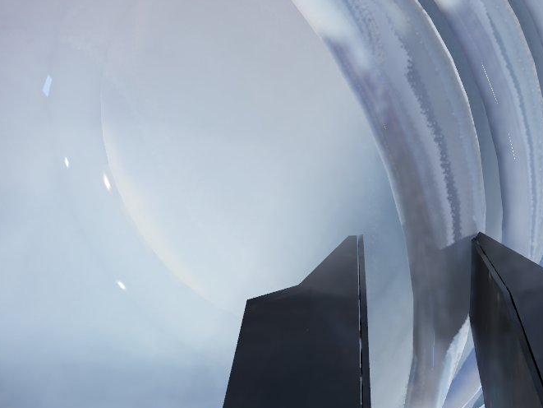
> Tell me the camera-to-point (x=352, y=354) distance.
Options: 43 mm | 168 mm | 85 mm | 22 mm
85 mm
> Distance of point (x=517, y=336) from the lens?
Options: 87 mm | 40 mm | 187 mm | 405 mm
87 mm
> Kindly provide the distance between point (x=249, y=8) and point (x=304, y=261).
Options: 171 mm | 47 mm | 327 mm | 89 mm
47 mm
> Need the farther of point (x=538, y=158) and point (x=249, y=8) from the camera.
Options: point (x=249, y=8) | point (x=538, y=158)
point (x=249, y=8)
